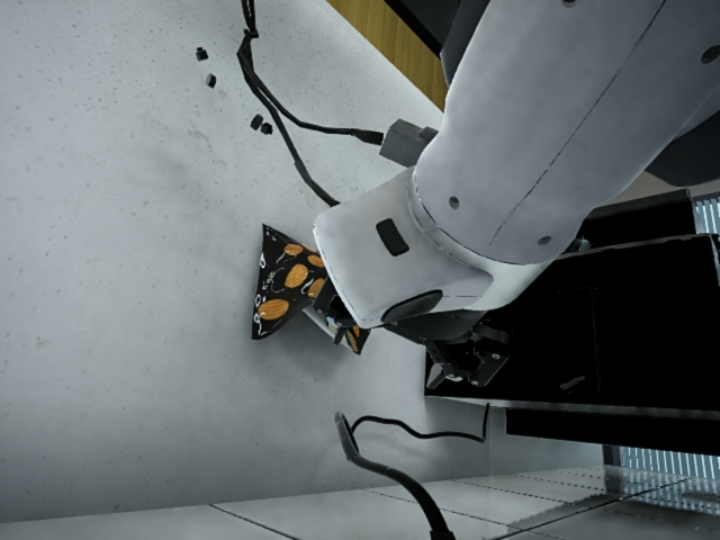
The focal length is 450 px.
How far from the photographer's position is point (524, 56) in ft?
0.479

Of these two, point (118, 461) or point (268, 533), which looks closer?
point (268, 533)

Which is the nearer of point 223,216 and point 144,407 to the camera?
point 144,407

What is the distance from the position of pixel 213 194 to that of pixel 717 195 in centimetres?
196.8

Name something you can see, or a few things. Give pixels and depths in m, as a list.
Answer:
- black power cord (438, 523): 0.184 m

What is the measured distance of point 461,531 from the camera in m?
0.382

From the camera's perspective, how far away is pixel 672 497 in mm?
697

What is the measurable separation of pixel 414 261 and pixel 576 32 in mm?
113

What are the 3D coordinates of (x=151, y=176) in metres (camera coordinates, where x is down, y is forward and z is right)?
(-0.084, 0.403, -0.187)

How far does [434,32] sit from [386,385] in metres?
0.671

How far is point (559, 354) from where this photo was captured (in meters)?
0.556

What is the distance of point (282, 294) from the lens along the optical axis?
0.456 metres

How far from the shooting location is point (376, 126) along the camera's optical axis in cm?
66.9

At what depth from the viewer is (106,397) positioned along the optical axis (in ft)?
1.150

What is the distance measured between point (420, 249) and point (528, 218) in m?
0.053

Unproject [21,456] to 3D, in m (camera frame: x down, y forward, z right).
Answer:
(0.127, 0.307, -0.231)

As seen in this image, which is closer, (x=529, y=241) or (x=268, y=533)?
(x=529, y=241)

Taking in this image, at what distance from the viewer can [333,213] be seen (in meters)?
0.232
